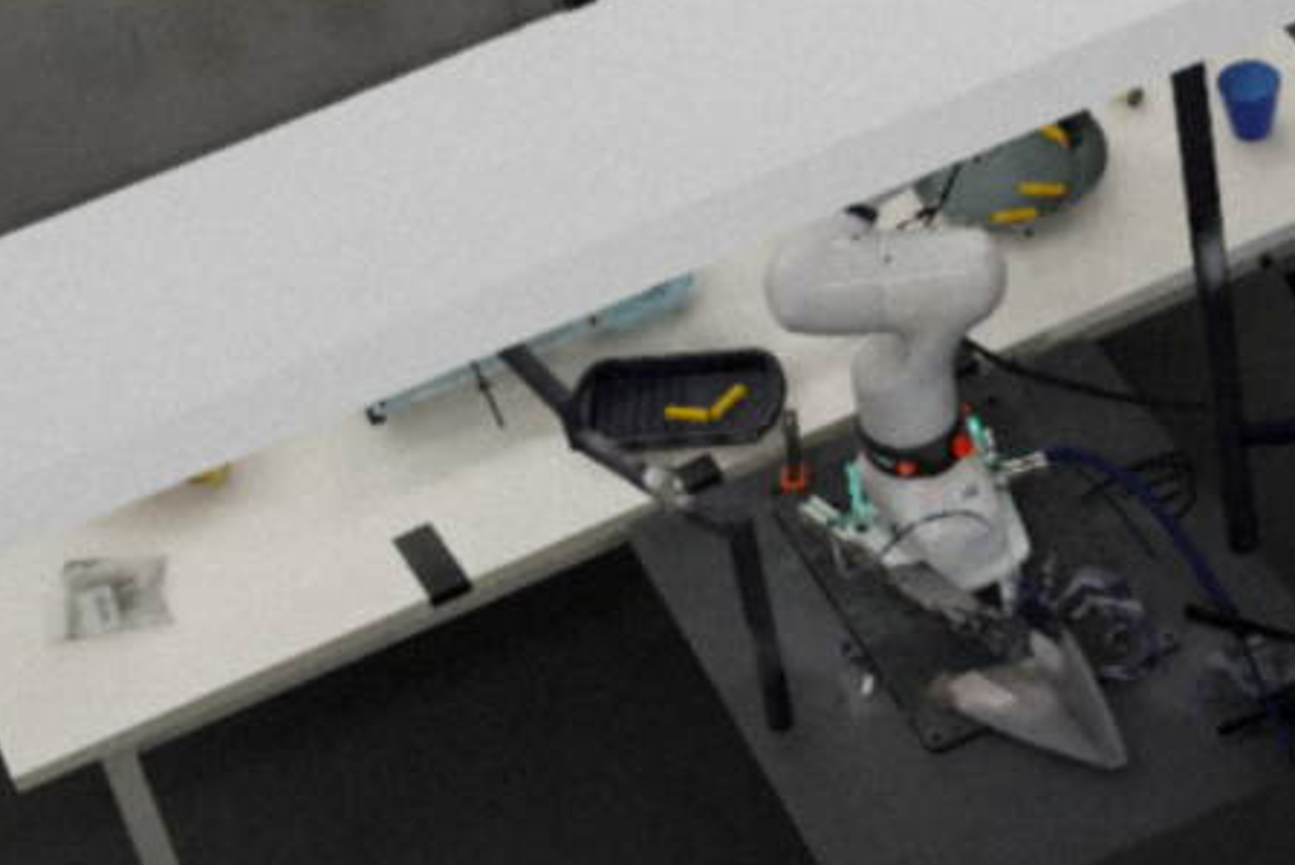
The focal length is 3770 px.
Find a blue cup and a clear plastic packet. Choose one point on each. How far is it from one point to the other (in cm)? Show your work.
Blue cup: pixel (1244, 88), depth ≈ 470.5 cm
Clear plastic packet: pixel (93, 606), depth ≈ 441.8 cm
Difference across the image ≈ 152.5 cm
Depth difference = 470.5 - 441.8 = 28.7 cm
Total distance = √(difference across the image² + depth difference²) = √(152.5² + 28.7²) = 155.2 cm
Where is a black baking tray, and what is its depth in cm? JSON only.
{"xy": [620, 391], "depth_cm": 454.2}
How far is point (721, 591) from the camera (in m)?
4.259
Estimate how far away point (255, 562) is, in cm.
443.3
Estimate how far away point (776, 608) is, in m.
4.224
